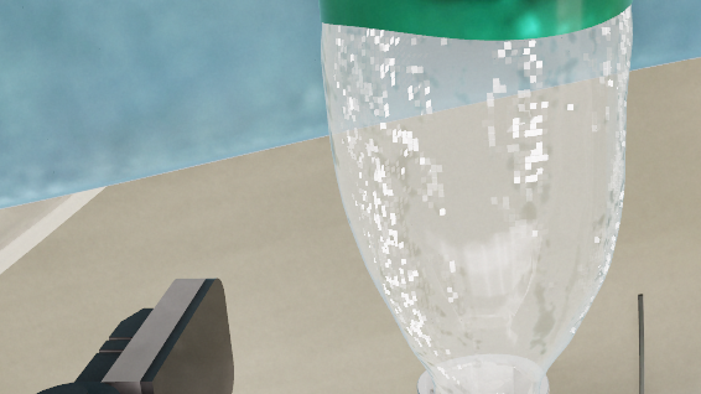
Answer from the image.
gripper to the spot at pixel (343,21): go left or go right? Left.
Estimate the gripper-frame move that brings the fingertips to the spot at pixel (130,8). Round it. Left by 8 centimeters, up by 4 centimeters and forward by 8 centimeters.
Along the viewing direction, how far away is the spot at pixel (343,21)? Round it. 17 centimeters.
